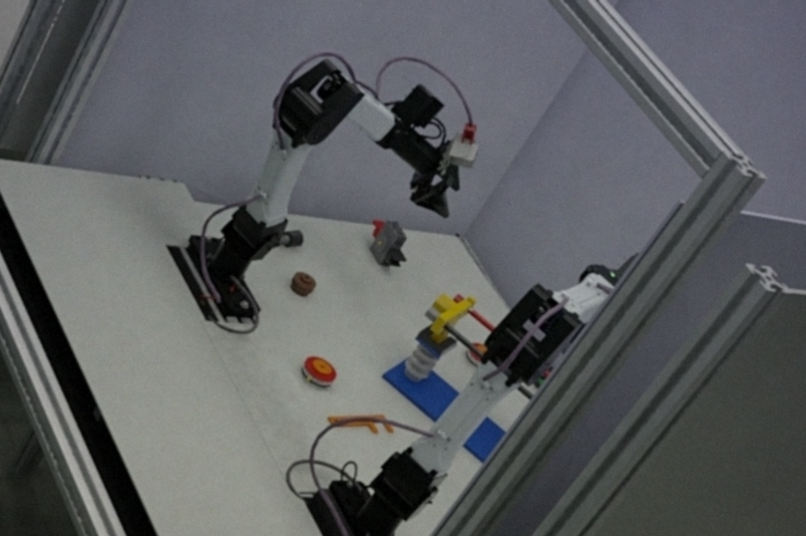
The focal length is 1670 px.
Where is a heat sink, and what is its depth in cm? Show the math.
Pixel: (389, 237)
Endpoints: (388, 220), (388, 266)
Apparent size = 266 - 220 = 46 px
Real size ≈ 9.4 cm
Distance from the camera = focal length × real size / apparent size = 1670 × 9.4 / 46 = 341.3 cm
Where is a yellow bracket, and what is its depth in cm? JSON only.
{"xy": [446, 306], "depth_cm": 295.5}
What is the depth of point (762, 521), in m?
2.137
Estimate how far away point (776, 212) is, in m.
2.994
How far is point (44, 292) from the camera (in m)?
2.797
